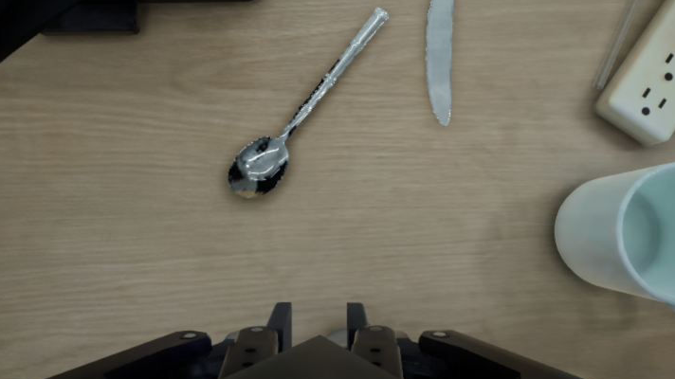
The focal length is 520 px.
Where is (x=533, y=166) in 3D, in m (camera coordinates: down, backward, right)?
(-0.017, -0.373, 0.141)

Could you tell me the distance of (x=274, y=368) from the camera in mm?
63

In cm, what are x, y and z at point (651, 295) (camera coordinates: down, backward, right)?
(5.7, -27.9, 16.8)

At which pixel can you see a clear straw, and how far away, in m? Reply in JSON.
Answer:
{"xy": [603, 73], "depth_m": 0.372}

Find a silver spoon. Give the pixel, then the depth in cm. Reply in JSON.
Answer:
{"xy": [265, 161], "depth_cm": 36.9}

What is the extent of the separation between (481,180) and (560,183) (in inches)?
2.24

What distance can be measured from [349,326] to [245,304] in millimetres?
214

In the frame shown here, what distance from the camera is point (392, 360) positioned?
117 mm

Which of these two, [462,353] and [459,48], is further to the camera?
[459,48]

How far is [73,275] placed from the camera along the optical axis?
36.3 cm

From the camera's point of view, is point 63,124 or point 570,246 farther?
point 63,124

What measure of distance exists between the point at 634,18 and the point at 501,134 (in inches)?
5.17

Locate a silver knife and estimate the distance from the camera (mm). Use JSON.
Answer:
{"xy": [434, 61], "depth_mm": 375}

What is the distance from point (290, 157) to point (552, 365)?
9.23 inches

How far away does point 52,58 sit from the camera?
37.4cm

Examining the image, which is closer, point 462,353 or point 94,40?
point 462,353

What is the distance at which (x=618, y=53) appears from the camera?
380mm

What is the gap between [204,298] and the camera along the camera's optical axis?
0.363 m

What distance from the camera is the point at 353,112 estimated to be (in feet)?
1.228

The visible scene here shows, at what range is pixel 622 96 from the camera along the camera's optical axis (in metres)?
0.351
